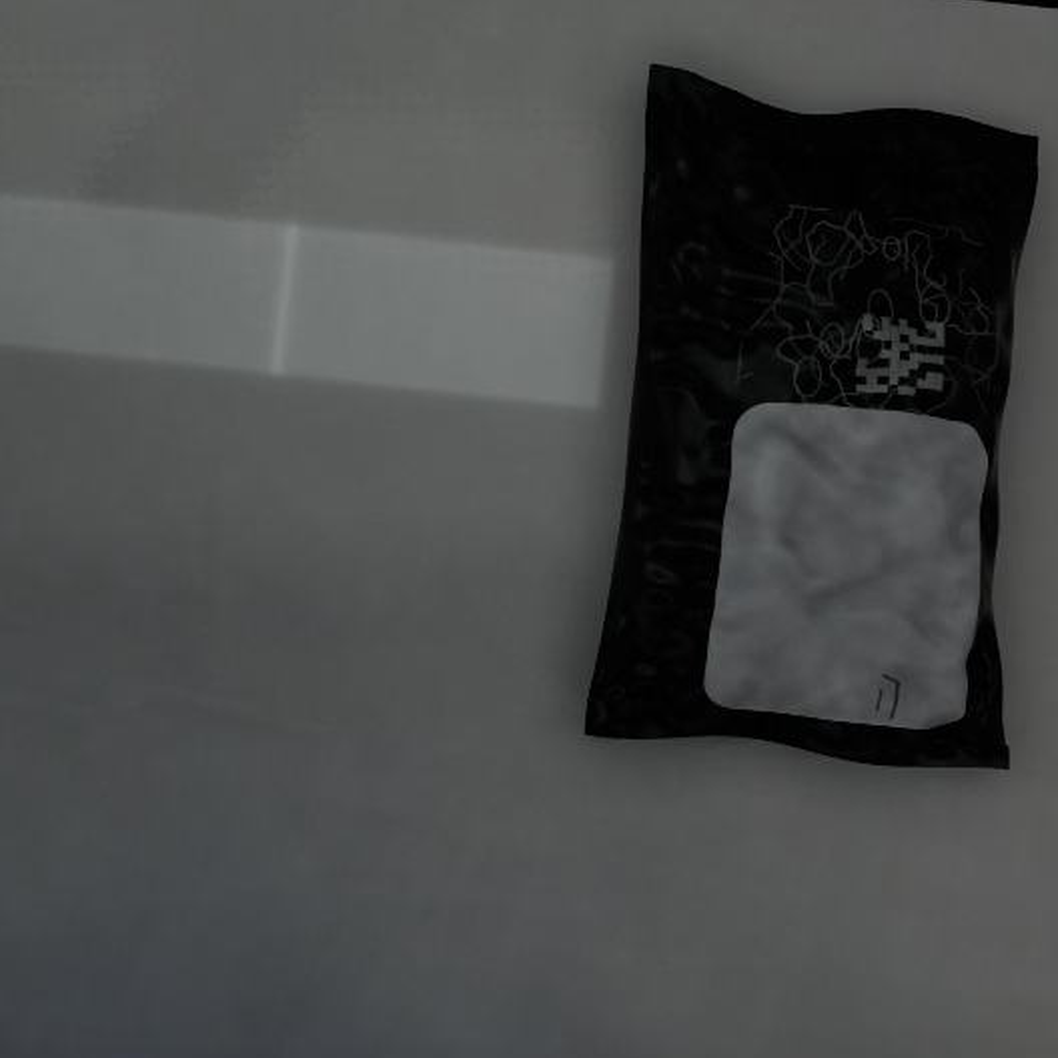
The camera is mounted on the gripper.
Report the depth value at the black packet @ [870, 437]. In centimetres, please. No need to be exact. Roughly 20 cm.
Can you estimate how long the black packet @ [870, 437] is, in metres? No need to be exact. Roughly 0.13 m.
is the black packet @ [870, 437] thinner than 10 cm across Yes.
